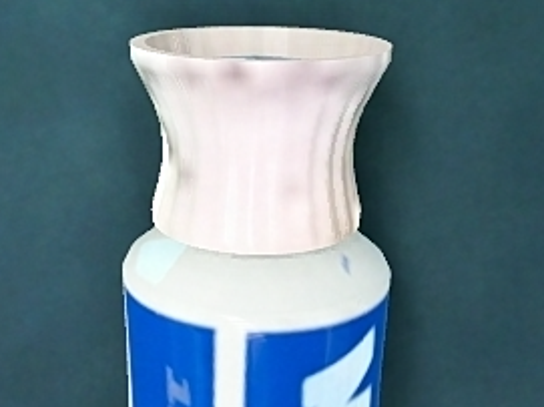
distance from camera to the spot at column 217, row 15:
11.6 cm
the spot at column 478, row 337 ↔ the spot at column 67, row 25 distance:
8.0 cm
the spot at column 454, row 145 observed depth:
12.4 cm
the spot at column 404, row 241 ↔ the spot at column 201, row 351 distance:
4.6 cm
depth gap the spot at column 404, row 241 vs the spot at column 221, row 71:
4.3 cm
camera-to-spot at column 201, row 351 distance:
9.4 cm
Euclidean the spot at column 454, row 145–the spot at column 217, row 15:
3.9 cm
